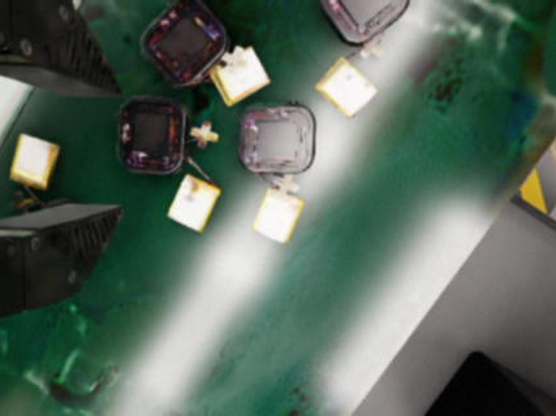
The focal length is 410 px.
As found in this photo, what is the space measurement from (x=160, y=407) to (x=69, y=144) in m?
0.182

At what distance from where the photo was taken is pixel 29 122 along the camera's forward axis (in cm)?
25.2

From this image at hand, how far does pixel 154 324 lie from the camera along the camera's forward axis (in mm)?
265

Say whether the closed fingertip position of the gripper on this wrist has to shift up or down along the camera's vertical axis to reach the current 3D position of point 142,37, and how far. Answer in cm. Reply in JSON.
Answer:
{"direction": "up", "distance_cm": 7.2}

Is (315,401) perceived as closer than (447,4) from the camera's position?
No

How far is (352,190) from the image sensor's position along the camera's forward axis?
0.253 metres

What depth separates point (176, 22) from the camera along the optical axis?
0.237 metres

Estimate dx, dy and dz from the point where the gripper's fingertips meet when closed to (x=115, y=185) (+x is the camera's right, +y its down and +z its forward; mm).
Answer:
(-15, 13, 58)

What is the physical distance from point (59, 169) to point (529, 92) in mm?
292

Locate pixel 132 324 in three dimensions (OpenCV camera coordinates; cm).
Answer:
(-9.6, 7.6, 26.5)

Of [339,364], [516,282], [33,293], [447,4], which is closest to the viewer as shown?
[33,293]

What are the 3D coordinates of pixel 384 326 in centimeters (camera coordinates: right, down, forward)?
(6.9, 7.7, 26.2)

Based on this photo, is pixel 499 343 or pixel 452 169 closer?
pixel 452 169

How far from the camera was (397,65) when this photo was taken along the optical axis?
24.4 cm

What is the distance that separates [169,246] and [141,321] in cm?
5.4

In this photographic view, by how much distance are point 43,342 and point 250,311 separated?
13.9 cm

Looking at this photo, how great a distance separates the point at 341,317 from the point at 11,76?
0.706 ft

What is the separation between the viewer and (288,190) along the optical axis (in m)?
0.253

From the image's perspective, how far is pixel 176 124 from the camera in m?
0.242

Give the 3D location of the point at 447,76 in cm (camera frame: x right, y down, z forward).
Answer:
(10.1, -7.9, 24.4)

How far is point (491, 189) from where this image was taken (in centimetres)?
25.1

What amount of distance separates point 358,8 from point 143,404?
284 millimetres

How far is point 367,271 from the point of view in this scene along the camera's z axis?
0.258m

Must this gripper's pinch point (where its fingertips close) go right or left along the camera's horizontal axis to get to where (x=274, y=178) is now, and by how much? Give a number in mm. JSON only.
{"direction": "right", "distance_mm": 86}

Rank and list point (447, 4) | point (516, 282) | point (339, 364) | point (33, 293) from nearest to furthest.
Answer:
point (33, 293)
point (447, 4)
point (339, 364)
point (516, 282)

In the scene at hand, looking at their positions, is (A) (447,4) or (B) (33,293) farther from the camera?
(A) (447,4)

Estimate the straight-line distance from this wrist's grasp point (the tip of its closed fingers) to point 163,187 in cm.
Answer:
6.2
